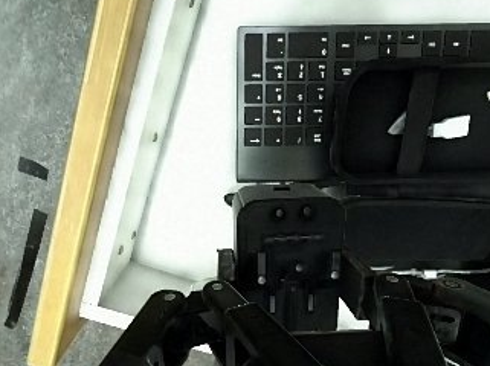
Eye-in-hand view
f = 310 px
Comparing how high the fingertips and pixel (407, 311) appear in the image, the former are higher.
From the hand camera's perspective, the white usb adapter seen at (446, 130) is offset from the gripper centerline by 2.7 in up.
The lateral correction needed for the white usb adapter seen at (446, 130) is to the right.
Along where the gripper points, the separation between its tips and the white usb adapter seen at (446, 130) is 4.6 in.
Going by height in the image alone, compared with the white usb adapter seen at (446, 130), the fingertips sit lower.
